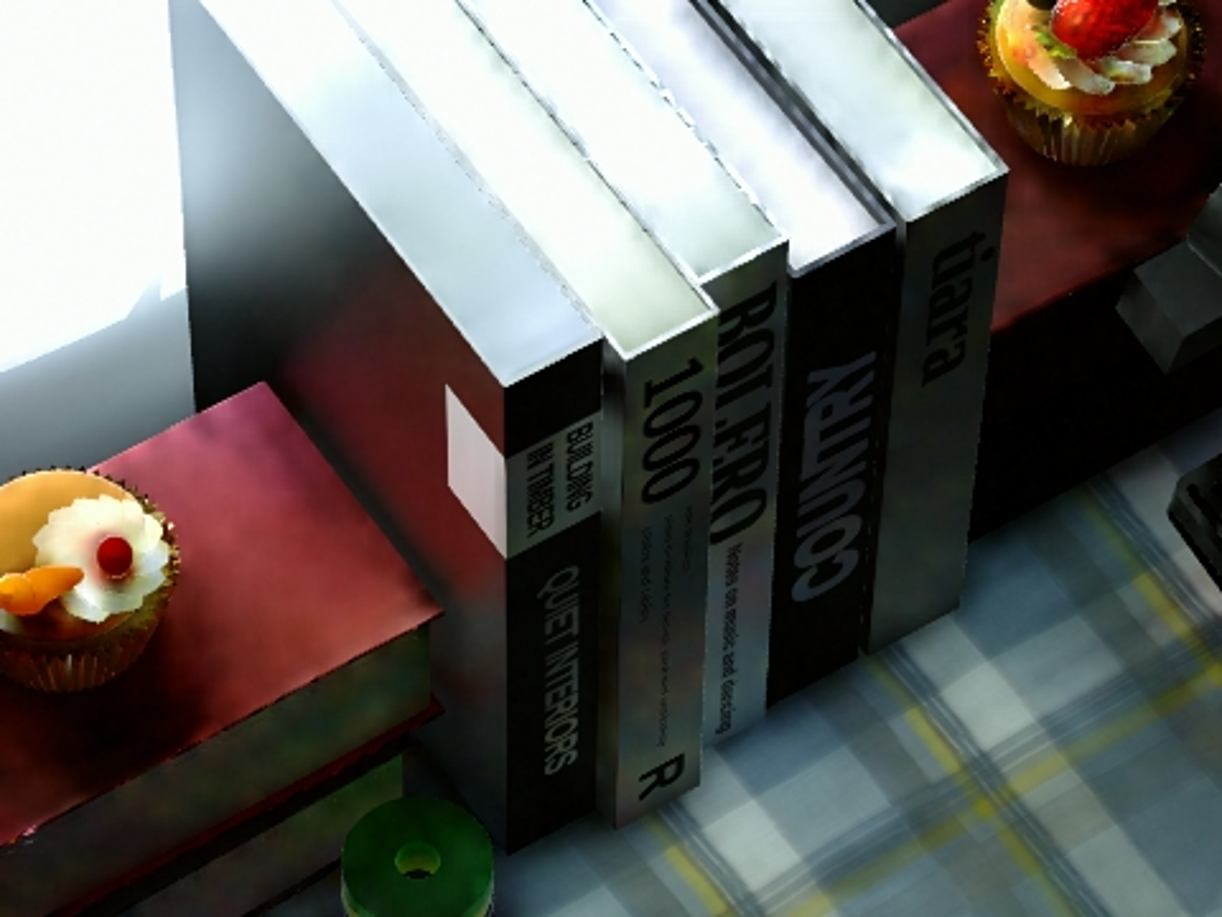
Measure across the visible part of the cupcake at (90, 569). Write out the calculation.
True size ≈ 6.1 cm
Opposite edges: (90, 473), (90, 690)
Size in pixels = 690 - 473 = 217 px
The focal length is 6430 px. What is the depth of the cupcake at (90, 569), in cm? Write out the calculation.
Distance from the camera = focal length × true size / size in pixels = 6430 × 6.1 / 217 = 180.8 cm
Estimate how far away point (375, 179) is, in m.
1.759
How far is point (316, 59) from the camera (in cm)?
178.3
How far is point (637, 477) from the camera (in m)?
1.774
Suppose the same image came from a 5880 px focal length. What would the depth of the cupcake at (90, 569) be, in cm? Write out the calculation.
Distance from the camera = focal length × true size / size in pixels = 5880 × 6.1 / 217 = 165.3 cm
